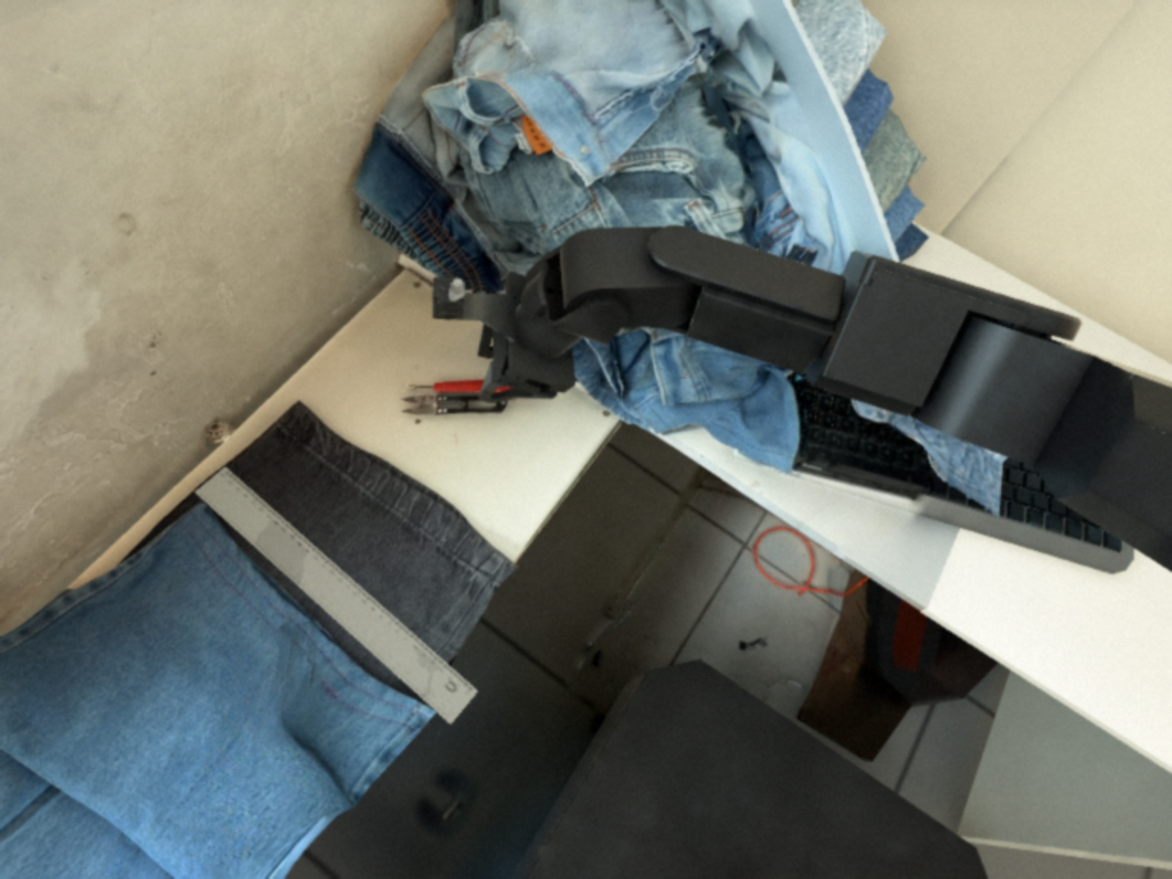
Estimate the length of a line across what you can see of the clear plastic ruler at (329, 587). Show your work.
Real size: about 31.0 cm
Endpoints: (209, 480), (464, 707)
Apparent size = sqrt((464 - 209)^2 + (707 - 480)^2) = 341 px
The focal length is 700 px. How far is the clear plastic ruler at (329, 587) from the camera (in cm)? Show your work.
Depth = focal length * real size / apparent size = 700 * 31.0 / 341 = 63.6 cm
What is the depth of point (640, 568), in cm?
142.8
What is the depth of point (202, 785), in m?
0.521
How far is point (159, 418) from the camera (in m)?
0.604
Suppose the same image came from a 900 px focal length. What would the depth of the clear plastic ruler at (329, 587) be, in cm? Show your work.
Depth = focal length * real size / apparent size = 900 * 31.0 / 341 = 81.8 cm
